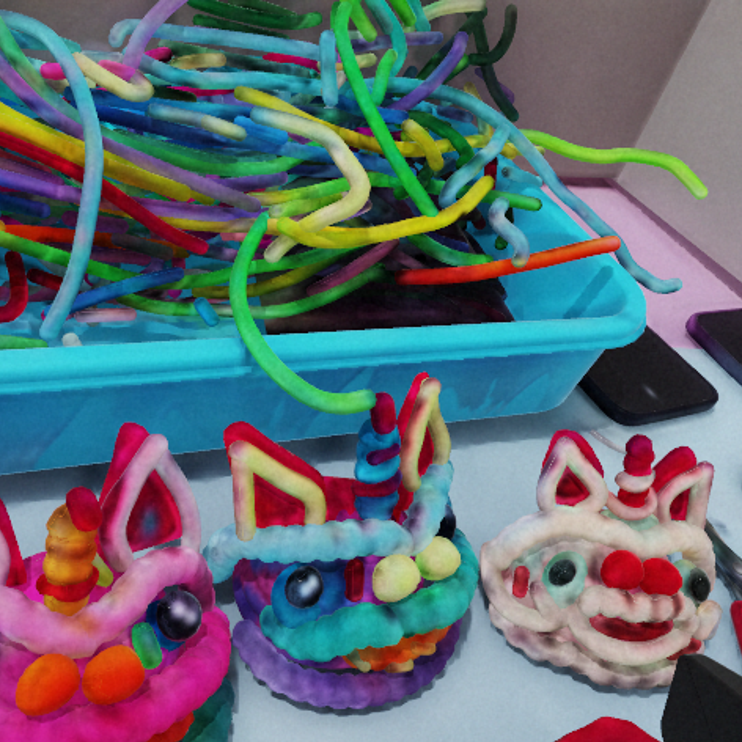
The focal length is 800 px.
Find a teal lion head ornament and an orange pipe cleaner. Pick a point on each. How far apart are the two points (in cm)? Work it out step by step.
Teal lion head ornament: pixel (335, 576), depth ≈ 25.8 cm
Orange pipe cleaner: pixel (483, 272), depth ≈ 36.9 cm
Difference across the image ≈ 13.3 cm
Depth difference = 36.9 − 25.8 = 11.1 cm
Straight-line distance = √(difference across the image² + depth difference²) = √(13.3² + 11.1²) = 17.3 cm
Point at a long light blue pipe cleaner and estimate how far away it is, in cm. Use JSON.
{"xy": [440, 93], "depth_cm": 39.9}
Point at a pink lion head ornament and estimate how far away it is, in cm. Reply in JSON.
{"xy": [96, 686], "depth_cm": 20.6}
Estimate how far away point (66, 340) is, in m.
0.329
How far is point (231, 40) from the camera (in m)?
0.367
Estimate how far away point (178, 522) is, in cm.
25.6
